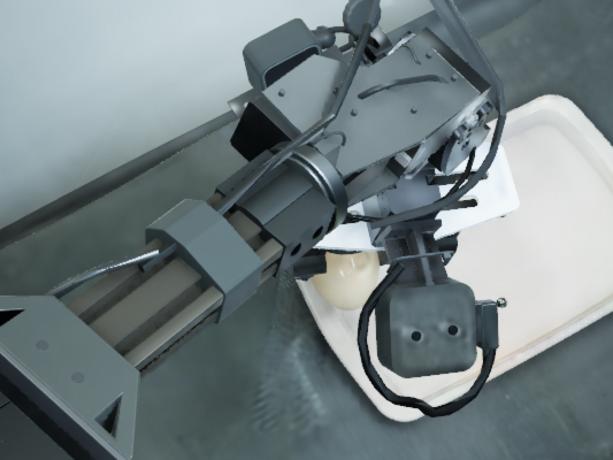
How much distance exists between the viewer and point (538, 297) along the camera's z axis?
3.610ft

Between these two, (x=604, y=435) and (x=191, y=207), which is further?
(x=604, y=435)

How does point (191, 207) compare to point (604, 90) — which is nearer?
point (191, 207)

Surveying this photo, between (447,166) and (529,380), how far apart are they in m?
0.247

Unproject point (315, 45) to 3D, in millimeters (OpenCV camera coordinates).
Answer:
(6, -119, 1123)

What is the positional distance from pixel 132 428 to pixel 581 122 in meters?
0.539

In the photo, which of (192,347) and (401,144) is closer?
(401,144)

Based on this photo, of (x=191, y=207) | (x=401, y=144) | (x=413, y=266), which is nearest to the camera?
(x=191, y=207)

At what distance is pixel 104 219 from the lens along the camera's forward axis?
3.711 feet

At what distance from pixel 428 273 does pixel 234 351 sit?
229mm

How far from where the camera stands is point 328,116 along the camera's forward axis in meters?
0.786

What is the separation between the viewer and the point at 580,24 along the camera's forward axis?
3.868ft

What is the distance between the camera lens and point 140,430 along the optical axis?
107.5 centimetres

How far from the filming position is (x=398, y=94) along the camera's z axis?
81.6 cm

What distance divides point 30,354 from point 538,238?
499 mm

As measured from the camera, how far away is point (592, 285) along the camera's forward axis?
1103 mm

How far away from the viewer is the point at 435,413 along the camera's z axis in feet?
2.961

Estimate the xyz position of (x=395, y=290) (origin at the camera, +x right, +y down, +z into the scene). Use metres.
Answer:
(0.045, 0.031, 0.894)

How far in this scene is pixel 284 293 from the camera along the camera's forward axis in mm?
1108

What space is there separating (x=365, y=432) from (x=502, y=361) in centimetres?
9.5

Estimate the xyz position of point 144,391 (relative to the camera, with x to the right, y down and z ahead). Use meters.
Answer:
(-0.101, 0.100, 1.085)

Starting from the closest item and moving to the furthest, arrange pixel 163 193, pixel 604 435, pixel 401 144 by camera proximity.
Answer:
pixel 401 144 < pixel 604 435 < pixel 163 193

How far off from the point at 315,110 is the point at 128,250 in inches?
13.95
